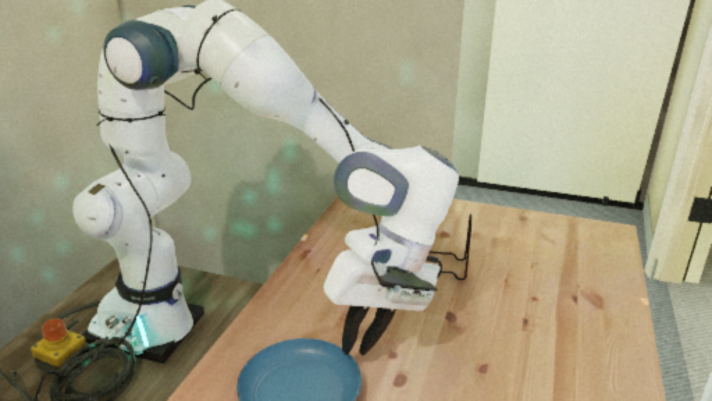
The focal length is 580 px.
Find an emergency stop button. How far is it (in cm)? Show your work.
Location: (52, 347)
Endpoints: (43, 331), (66, 359)
Size in pixels = √((66 - 43)² + (359 - 331)²) = 36 px
Actual size ≈ 7.1 cm
Depth = focal length × actual size / size in pixels = 580 × 7.1 / 36 = 114.4 cm
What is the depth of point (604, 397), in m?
0.912
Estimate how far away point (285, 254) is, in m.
1.809
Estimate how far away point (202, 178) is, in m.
1.768
